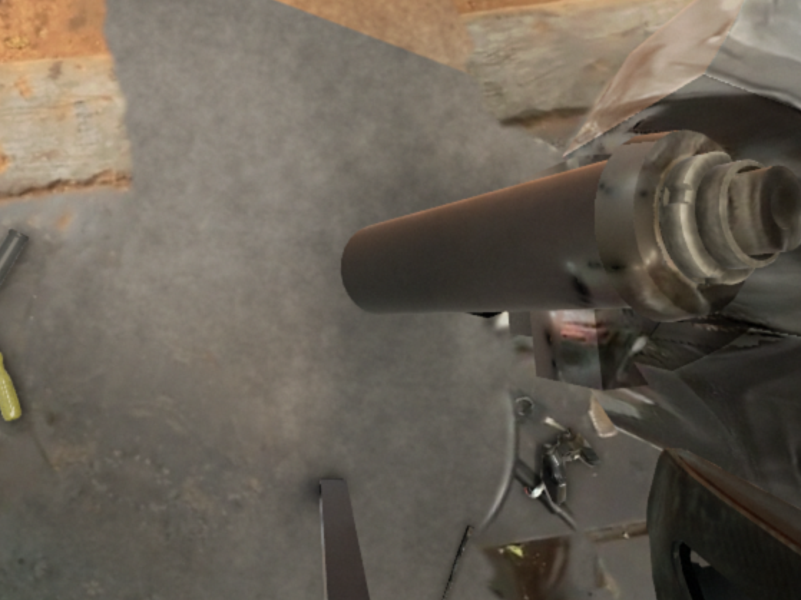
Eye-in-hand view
How far does the arm still need to advance before the fingertips are even with the stepped metal cylinder?
(A) 21 cm
(B) 11 cm
(C) 3 cm
(D) 6 cm
(B) 11 cm
Could you tell me the side and height adjustment to line the gripper up with the stepped metal cylinder?
(A) 11 cm to the right, 1 cm up
(B) 11 cm to the left, 1 cm up
(A) 11 cm to the right, 1 cm up
Is point x=348, y=251 at a distance of less than 18 cm from the tips of the gripper fingers?
(A) Yes
(B) No
(B) No
Point x=482, y=310: left or right of the hand?
(A) left
(B) right
(B) right
